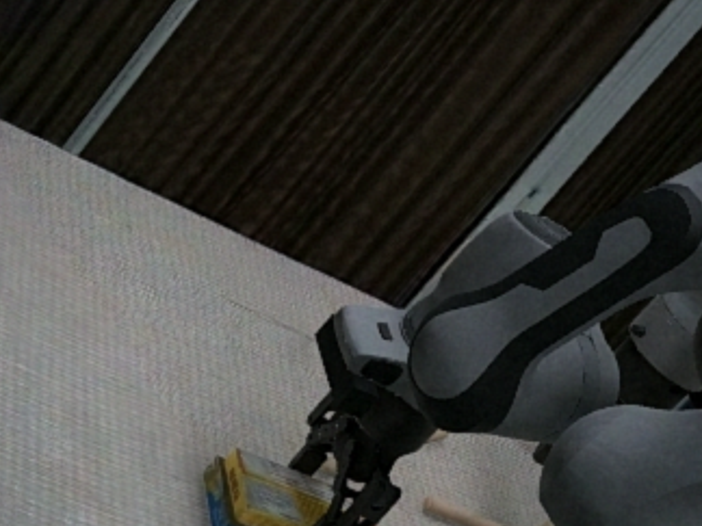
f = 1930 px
| the plain wooden drumstick near 460,518 observed depth | 184 cm |
| the yellow food packet near 293,514 observed depth | 160 cm |
| pixel 404,189 observed depth | 220 cm |
| pixel 330,356 observed depth | 154 cm |
| pixel 683,55 observed depth | 218 cm |
| pixel 479,122 observed depth | 216 cm |
| depth of pixel 690,301 | 172 cm |
